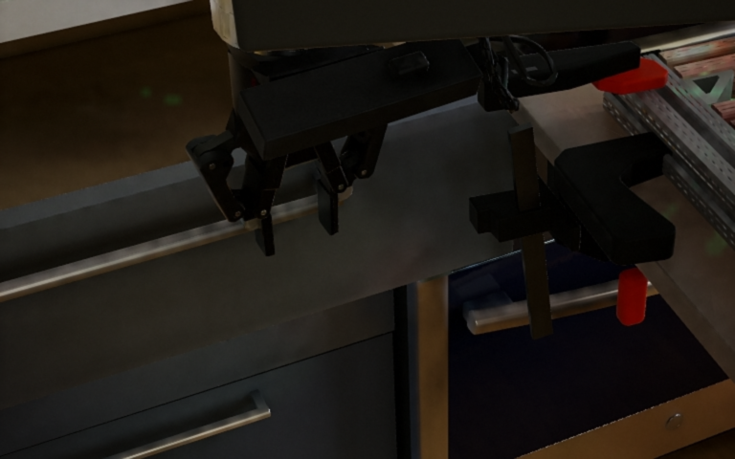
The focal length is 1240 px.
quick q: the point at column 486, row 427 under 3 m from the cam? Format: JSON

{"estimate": true}

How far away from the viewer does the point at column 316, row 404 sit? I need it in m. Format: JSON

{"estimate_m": 1.46}

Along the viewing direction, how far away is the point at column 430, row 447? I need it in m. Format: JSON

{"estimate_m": 1.51}

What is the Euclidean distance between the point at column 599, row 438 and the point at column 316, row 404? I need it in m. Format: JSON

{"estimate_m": 0.42}

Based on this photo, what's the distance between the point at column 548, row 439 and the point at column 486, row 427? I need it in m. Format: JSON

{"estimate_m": 0.11}

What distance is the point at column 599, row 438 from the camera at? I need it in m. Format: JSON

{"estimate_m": 1.64}

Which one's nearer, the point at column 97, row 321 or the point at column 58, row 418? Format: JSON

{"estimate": "point at column 97, row 321"}

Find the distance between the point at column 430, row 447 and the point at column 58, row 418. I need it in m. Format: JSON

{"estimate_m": 0.45}

